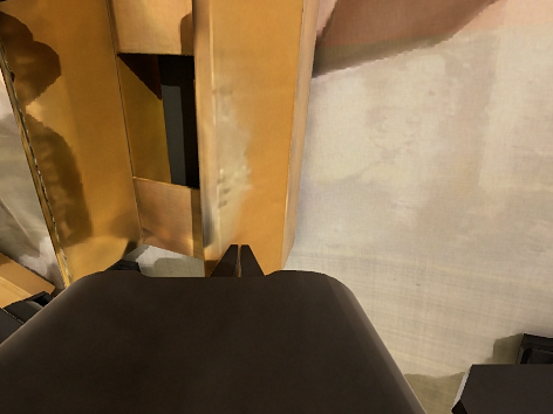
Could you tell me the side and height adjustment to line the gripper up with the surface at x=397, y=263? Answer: 11.7 cm to the right / 5.8 cm down
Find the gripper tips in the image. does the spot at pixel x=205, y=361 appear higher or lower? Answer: lower
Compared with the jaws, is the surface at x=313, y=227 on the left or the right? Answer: right
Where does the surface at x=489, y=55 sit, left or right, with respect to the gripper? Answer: right
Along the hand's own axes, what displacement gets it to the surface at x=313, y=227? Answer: 5.6 cm to the right / 4.5 cm down / 7.5 cm forward
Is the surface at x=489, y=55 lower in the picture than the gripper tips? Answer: no
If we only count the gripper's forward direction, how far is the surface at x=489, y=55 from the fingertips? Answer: 5.4 cm
